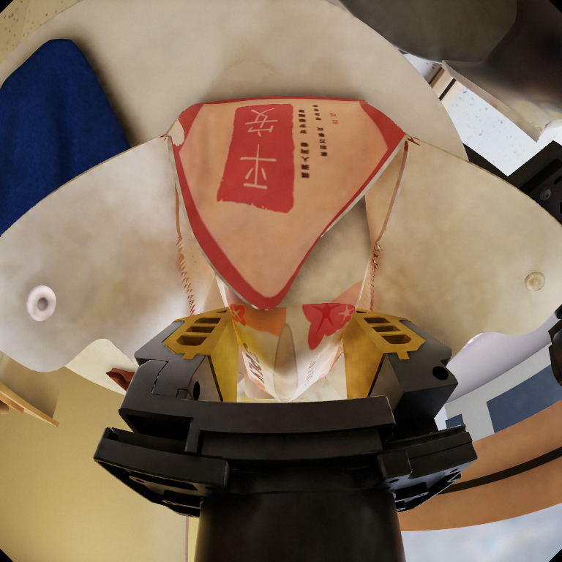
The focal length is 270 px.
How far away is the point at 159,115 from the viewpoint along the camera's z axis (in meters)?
0.12

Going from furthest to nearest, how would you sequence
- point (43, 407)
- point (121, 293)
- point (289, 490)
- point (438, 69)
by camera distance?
1. point (43, 407)
2. point (438, 69)
3. point (121, 293)
4. point (289, 490)

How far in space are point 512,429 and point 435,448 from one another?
0.41m

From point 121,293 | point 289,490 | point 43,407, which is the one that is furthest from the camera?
point 43,407

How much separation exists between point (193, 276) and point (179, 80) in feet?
0.36

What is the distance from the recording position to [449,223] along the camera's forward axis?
78mm

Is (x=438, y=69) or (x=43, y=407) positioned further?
(x=43, y=407)

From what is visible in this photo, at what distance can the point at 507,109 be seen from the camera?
18.7 cm

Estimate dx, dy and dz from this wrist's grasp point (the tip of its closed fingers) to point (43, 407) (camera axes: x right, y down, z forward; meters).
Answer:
(-1.498, 0.778, 0.927)

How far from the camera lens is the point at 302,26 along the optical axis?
0.09 meters

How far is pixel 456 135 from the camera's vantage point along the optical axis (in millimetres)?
127

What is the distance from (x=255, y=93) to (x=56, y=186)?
13.4 centimetres

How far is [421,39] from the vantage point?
248 mm

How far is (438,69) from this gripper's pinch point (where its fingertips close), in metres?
0.94

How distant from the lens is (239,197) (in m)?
0.09

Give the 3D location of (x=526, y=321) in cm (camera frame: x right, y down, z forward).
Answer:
(10.0, 1.7, 7.6)

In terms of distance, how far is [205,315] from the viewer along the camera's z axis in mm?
121

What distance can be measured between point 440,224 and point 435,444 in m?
0.07

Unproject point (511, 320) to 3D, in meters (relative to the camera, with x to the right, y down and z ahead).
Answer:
(0.093, 0.016, 0.079)

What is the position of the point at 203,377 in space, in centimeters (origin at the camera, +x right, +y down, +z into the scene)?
(-2.3, 2.9, 7.5)

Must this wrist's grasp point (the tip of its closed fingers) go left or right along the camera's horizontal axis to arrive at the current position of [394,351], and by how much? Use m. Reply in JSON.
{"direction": "right", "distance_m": 0.031}

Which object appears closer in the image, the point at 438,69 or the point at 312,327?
the point at 312,327

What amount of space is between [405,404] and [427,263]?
5.4cm

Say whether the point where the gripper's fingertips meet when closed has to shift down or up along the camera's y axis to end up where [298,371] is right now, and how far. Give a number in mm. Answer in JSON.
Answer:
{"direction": "down", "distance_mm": 18}

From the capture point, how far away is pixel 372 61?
102mm

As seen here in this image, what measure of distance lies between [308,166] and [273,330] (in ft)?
0.21

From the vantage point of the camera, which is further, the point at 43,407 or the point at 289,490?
the point at 43,407
